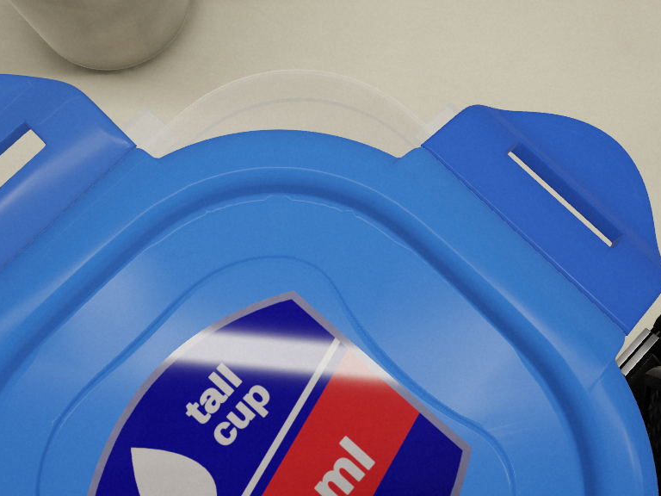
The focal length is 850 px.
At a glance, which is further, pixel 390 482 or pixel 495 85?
pixel 495 85

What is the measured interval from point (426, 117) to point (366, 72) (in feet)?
0.095

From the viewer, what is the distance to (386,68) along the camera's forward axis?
0.327m

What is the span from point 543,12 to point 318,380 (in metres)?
0.270

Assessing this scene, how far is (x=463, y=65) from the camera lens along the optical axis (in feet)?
1.075

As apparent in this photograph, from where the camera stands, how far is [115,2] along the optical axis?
0.892ft

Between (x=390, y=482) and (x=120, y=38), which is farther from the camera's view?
(x=120, y=38)

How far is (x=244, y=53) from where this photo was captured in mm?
328

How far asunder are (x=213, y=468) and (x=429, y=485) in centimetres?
2.5

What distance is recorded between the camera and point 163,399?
0.099 meters

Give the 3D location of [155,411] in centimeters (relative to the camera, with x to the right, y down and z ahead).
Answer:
(-2.0, 1.9, 9.9)

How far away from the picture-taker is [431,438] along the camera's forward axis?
9.9 cm

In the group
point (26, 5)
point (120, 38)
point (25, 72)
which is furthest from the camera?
point (25, 72)

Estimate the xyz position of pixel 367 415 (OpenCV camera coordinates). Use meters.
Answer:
(0.004, 0.019, 0.099)

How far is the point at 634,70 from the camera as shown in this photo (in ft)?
1.076

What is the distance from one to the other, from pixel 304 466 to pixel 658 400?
0.041 m

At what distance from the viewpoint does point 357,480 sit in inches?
3.84
